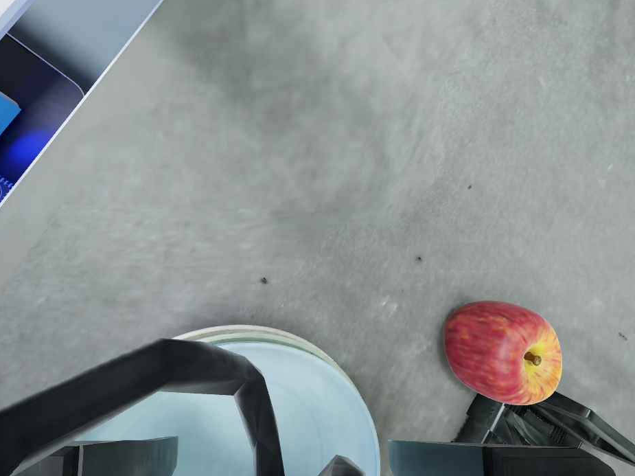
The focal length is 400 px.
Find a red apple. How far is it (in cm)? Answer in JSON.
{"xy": [501, 371], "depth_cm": 25.5}
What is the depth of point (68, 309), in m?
0.228
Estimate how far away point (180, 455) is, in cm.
22.4
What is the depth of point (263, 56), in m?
0.253
